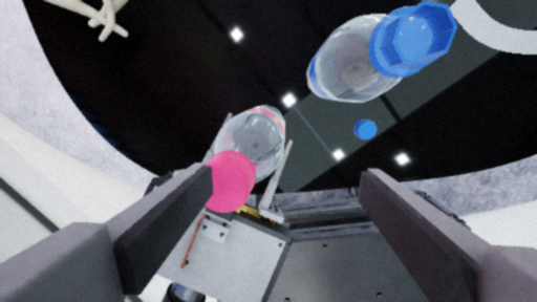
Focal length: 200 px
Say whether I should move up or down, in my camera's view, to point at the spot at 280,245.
down
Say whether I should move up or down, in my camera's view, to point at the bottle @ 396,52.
up
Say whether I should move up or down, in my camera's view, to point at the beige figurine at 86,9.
up
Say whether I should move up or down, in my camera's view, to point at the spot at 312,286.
down
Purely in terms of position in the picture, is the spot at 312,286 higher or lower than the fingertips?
lower
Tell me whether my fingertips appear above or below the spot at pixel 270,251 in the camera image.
above
